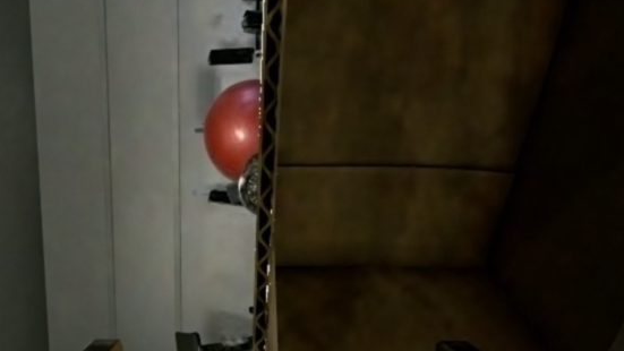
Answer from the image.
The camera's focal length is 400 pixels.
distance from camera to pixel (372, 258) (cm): 34
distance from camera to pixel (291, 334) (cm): 27
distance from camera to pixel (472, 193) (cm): 33
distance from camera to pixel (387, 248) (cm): 34
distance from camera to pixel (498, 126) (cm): 31
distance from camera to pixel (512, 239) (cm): 33
